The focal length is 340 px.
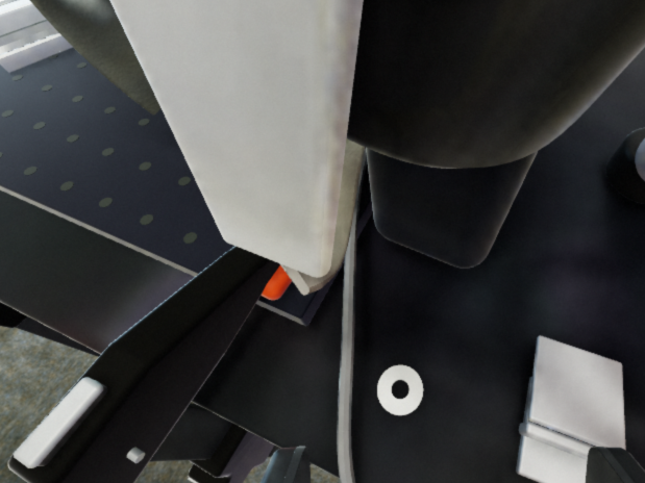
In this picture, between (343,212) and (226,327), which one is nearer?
(343,212)

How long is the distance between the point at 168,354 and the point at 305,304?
0.050 meters

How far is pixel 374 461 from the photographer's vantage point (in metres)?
0.123

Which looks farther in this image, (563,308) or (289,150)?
(563,308)

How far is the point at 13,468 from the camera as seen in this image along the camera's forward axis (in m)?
0.103

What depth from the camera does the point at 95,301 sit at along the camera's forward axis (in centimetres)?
18.2

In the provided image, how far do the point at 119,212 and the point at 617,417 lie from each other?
22.6cm

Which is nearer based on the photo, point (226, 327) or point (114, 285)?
point (226, 327)

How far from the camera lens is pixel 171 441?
0.464 feet

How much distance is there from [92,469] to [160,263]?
0.094 metres

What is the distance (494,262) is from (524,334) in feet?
0.116

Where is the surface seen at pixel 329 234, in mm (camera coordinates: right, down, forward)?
(2, -1, 61)

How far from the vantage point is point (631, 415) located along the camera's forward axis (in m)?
0.107

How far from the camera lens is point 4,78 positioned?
26.6 cm

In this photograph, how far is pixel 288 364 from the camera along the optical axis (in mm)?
148

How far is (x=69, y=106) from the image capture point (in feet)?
0.791

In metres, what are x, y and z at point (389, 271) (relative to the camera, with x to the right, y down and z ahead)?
(0.034, 0.014, 0.159)
